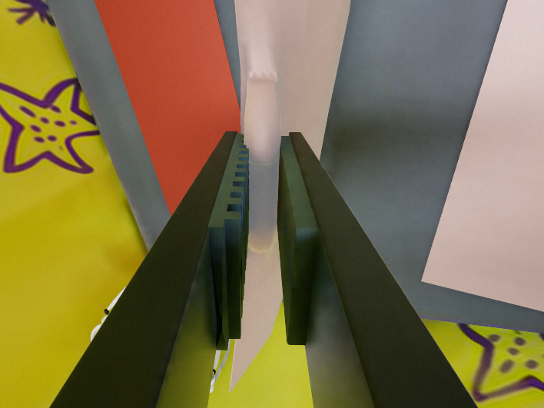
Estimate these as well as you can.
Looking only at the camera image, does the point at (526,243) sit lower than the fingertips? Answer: yes
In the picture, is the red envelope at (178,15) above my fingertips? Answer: yes
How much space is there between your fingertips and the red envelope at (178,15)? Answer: 7.4 in
